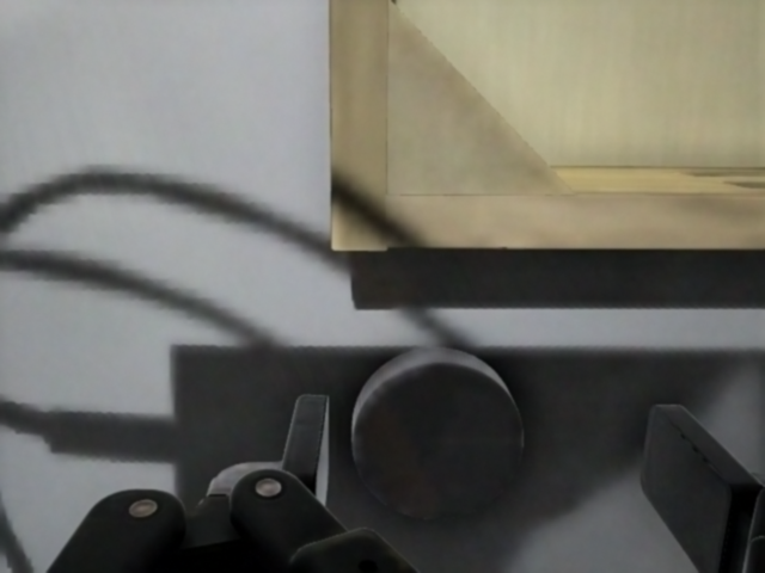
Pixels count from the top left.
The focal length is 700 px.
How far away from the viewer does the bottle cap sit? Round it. About 16 cm from the camera.
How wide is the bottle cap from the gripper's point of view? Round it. Looks like 4 cm.
